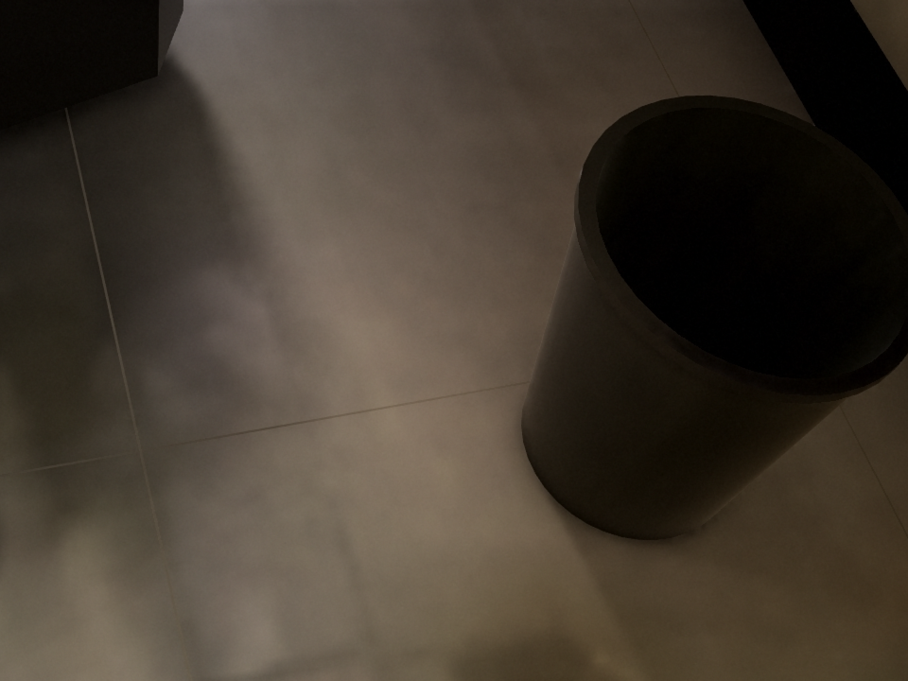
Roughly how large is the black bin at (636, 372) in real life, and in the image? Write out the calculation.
Real size ≈ 33.3 cm
Edges: (682, 534), (784, 111)
Size in pixels = √((784 − 682)² + (534 − 111)²) = 435 px
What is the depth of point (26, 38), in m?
1.01
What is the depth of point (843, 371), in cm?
93.7
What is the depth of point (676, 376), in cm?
82.8
